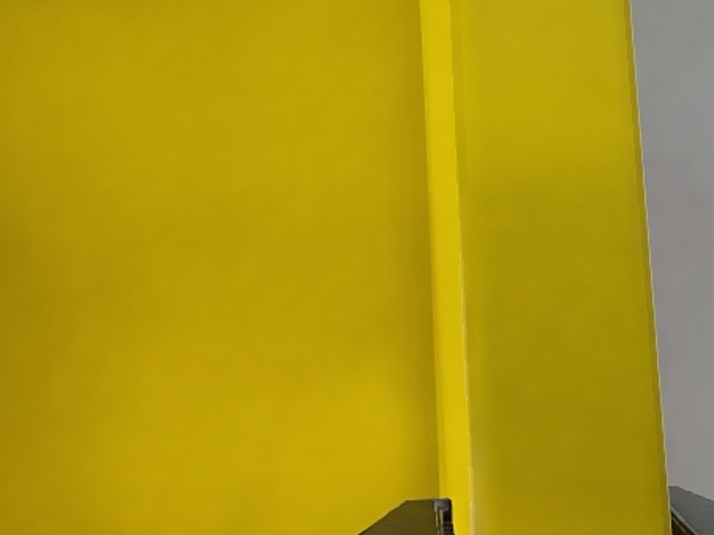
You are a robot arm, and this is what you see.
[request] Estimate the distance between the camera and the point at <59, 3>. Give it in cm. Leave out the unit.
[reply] 17.4
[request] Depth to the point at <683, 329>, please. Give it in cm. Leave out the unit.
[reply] 27.4
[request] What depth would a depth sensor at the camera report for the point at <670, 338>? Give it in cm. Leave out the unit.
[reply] 27.4
